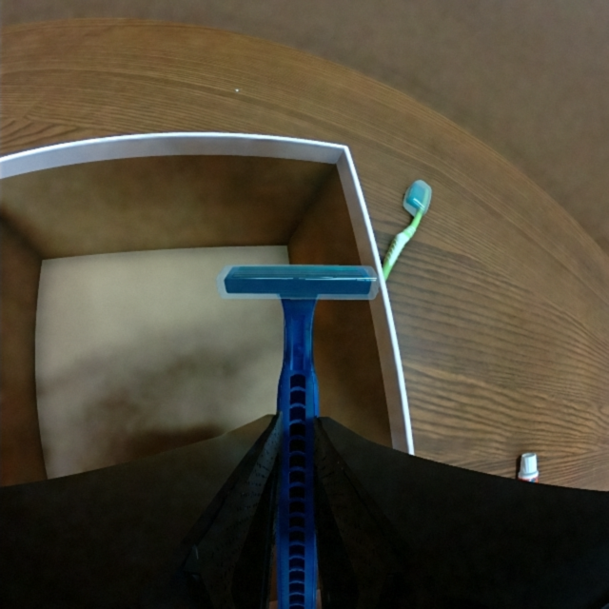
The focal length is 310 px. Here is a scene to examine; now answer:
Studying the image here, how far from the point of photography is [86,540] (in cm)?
1.2

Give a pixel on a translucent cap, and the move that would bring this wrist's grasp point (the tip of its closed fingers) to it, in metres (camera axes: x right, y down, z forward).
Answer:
[411,200], offset (0.097, -0.129, 0.172)

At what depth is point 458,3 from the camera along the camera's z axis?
0.20m

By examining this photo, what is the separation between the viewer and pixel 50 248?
152 millimetres

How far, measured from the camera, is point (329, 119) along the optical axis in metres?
0.28

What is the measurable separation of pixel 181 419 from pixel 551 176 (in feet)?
1.96

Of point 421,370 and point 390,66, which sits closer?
point 421,370

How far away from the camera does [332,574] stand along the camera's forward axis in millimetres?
46

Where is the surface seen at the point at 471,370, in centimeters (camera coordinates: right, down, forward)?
(14.7, 5.8, 24.2)

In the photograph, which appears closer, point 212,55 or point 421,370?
point 421,370

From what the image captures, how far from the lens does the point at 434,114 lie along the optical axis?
0.35m

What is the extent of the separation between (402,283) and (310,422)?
18.9cm

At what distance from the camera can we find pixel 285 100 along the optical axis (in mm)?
268

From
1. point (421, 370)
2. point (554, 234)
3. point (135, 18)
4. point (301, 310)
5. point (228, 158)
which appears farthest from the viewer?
point (554, 234)

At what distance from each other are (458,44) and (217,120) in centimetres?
30.0

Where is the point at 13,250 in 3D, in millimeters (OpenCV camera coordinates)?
(-168, -31, 123)

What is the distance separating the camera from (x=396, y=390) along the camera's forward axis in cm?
10.4

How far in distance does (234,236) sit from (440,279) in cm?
17.9
